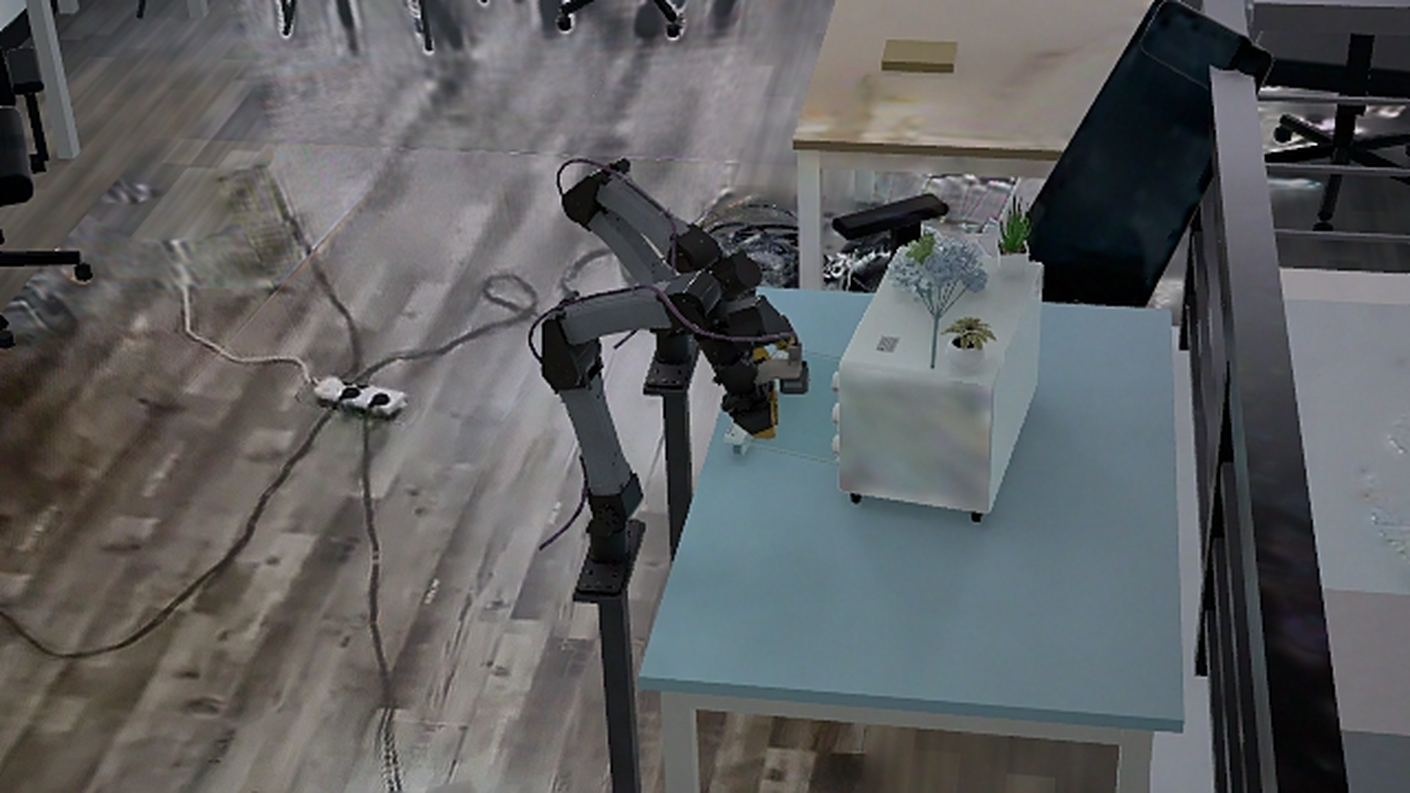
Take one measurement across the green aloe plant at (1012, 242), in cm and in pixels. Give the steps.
True size ≈ 11.3 cm
Endpoints: (1010, 274), (1015, 208)
Size in pixels = √((1015 − 1010)² + (274 − 208)²) = 66 px
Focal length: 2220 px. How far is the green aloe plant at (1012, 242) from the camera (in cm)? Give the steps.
Distance from the camera = focal length × true size / size in pixels = 2220 × 11.3 / 66 = 380.1 cm
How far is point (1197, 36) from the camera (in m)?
4.586
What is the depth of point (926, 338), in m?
3.623
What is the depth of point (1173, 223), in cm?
455.8
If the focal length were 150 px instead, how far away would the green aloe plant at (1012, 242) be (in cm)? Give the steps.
Distance from the camera = focal length × true size / size in pixels = 150 × 11.3 / 66 = 25.7 cm
